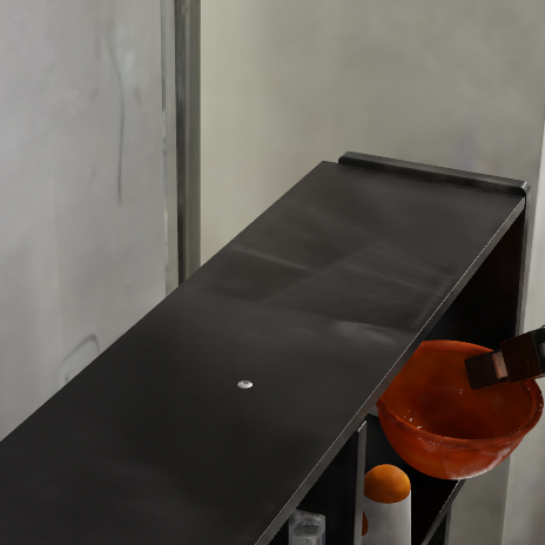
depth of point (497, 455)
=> 858 millimeters
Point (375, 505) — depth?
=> 824 millimeters
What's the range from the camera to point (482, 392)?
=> 931 millimeters
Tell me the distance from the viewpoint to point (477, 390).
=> 932 millimeters
